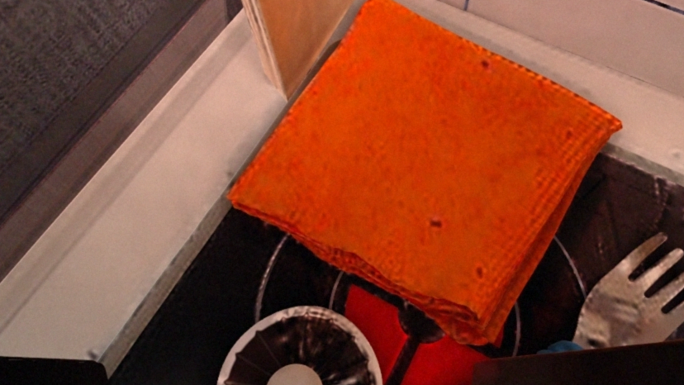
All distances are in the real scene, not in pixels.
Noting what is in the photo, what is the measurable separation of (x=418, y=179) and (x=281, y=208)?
1.85 inches

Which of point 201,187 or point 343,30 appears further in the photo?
point 343,30

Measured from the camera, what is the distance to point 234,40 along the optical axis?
0.212 metres

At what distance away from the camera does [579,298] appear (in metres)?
0.155

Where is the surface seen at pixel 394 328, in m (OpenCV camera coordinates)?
(0.017, 0.043, 0.155)

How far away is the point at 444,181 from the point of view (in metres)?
0.164

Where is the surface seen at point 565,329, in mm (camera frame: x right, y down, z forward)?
(71, 43, 152)

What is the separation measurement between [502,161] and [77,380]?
5.32 inches

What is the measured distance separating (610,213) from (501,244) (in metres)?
0.047

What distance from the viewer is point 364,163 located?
16.9 cm

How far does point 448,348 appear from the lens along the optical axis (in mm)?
151

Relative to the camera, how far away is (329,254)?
0.162 m

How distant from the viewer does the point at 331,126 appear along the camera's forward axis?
0.176 metres

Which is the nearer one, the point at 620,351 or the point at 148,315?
the point at 620,351

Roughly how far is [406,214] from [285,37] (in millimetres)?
76

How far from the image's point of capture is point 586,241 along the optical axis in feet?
0.534

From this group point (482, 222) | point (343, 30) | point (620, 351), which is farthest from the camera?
point (343, 30)
